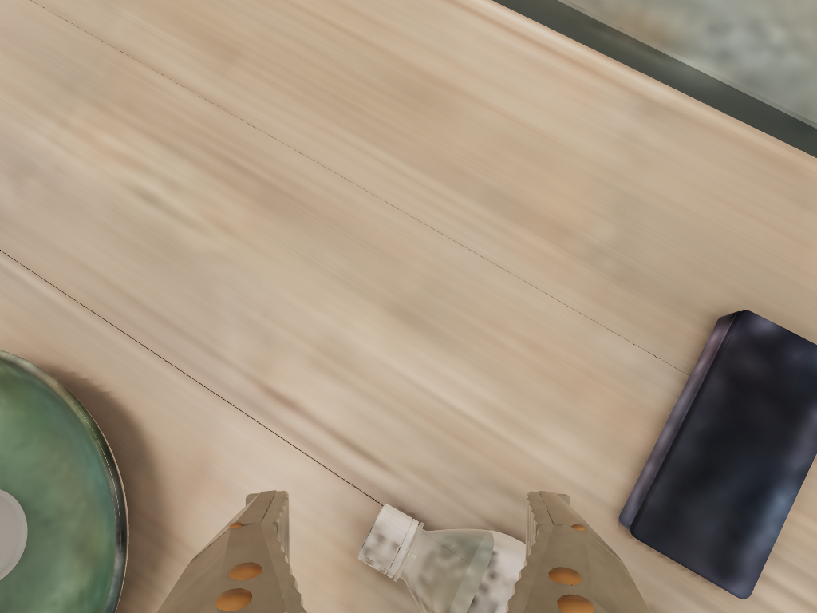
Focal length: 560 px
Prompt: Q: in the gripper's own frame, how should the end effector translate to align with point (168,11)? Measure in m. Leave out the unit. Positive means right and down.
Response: [-0.160, -0.259]

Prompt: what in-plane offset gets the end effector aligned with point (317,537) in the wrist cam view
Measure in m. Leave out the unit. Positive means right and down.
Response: [-0.050, +0.061]

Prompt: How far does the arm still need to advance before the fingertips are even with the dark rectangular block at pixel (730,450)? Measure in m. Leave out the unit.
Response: 0.083

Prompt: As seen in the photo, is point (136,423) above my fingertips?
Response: yes

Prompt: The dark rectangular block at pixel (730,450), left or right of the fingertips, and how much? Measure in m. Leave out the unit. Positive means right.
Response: +0.157

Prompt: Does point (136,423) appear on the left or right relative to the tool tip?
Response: left

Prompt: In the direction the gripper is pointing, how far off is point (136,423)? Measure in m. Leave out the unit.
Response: 0.139

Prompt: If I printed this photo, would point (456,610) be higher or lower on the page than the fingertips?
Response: lower

